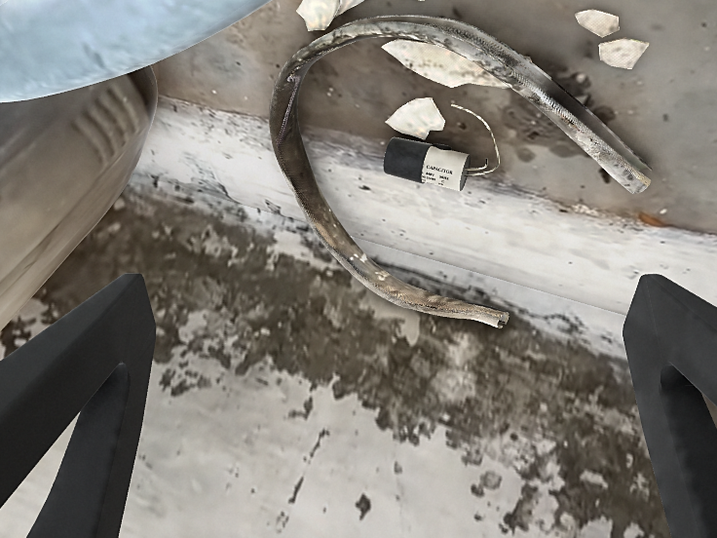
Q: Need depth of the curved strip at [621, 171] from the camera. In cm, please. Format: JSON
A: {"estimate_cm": 41.7}
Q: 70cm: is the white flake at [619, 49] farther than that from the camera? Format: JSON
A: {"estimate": false}
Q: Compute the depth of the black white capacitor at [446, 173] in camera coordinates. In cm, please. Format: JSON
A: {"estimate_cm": 47.4}
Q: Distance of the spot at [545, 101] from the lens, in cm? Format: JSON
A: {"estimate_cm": 39.1}
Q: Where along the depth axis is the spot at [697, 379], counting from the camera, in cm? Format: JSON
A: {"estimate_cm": 9.4}
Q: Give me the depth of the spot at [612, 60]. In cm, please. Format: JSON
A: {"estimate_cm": 38.6}
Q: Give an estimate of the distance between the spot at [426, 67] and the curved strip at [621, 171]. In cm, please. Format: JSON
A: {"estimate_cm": 14.0}
